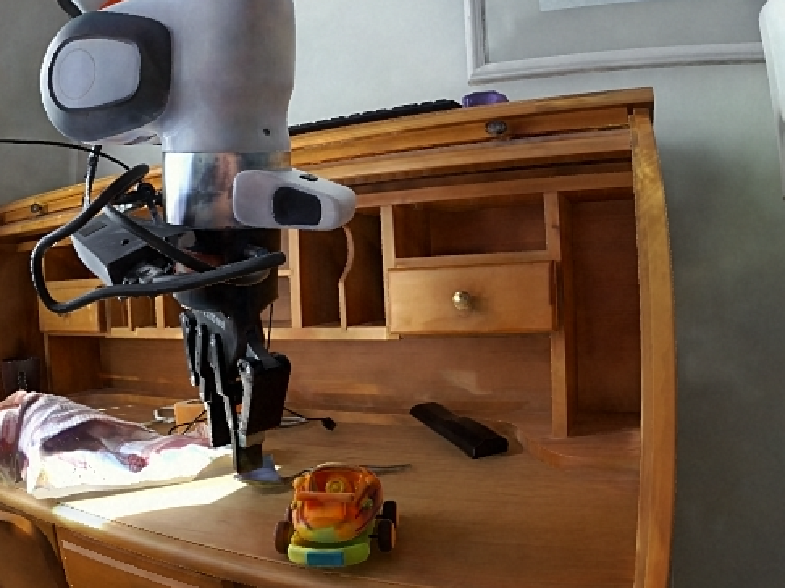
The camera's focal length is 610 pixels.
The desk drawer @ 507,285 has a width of 8.3 centimeters.
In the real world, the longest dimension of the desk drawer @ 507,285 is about 21.2 centimeters.
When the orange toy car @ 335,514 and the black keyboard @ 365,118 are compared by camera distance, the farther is the black keyboard.
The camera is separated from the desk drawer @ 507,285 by 71.9 centimeters.
